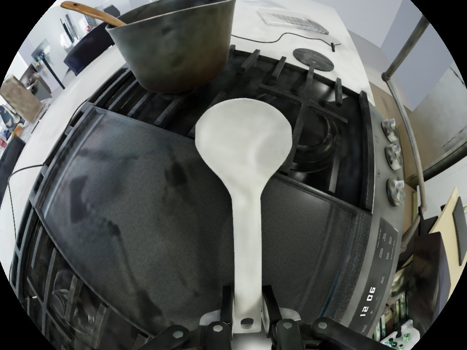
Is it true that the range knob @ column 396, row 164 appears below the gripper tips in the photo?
no
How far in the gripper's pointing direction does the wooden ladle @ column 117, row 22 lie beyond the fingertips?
approximately 4.0 centimetres
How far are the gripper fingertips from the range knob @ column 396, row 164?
approximately 31.6 centimetres
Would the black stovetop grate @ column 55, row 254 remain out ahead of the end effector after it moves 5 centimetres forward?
no
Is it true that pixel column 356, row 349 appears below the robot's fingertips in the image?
yes
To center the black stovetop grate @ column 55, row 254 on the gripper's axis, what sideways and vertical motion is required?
left by 26.3 centimetres, down by 2.4 centimetres
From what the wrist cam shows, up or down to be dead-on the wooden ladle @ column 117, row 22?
up
